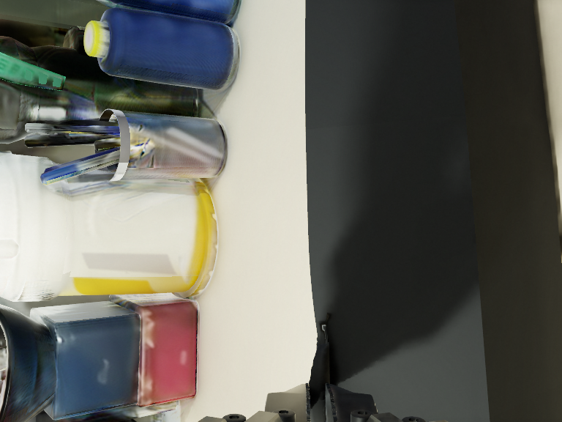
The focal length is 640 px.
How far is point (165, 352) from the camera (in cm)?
55.0
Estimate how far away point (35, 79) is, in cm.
45.5
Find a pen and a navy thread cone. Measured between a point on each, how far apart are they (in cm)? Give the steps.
Pen: at (102, 163), depth ≈ 47.7 cm
Navy thread cone: at (124, 50), depth ≈ 45.3 cm
Difference in the image plane ≈ 8.2 cm
Depth difference = 47.7 − 45.3 = 2.4 cm
Straight-line distance = √(difference in the image plane² + depth difference²) = √(8.2² + 2.4²) = 8.5 cm
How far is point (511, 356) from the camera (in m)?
0.24
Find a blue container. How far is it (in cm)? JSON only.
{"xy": [112, 324], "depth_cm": 52.4}
